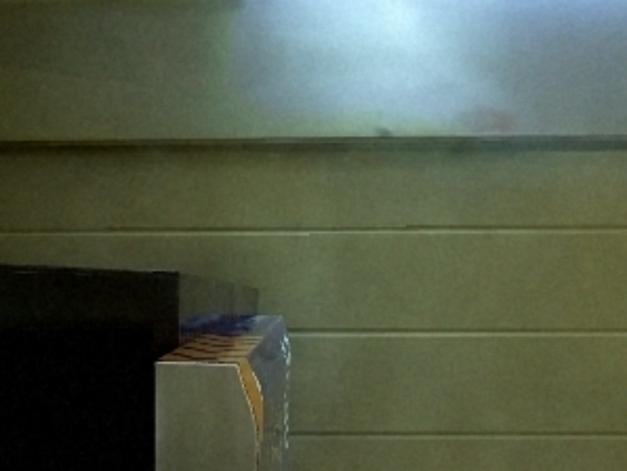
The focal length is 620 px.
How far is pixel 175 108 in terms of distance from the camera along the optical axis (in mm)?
512

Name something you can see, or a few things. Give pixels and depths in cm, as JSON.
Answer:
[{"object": "book", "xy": [232, 379], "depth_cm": 18.2}]

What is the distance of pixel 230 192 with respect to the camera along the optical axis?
52.0cm

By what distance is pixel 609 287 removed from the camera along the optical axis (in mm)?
507

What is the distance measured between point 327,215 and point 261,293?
84 mm

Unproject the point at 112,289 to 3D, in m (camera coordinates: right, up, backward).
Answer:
(-0.066, -0.018, -0.203)

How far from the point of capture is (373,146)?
52.2cm

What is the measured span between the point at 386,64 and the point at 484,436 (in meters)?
0.311

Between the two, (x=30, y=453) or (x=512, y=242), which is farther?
(x=512, y=242)

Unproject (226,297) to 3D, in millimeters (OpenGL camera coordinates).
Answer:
(-46, -33, -328)

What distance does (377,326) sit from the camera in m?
0.506

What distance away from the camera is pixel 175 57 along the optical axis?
0.517 meters

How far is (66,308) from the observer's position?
192mm

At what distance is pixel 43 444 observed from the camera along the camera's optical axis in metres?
0.372

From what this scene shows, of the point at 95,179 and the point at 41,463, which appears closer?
the point at 41,463

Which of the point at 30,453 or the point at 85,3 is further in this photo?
the point at 85,3

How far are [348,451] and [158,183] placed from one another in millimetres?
269

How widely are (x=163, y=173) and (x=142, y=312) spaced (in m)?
0.329
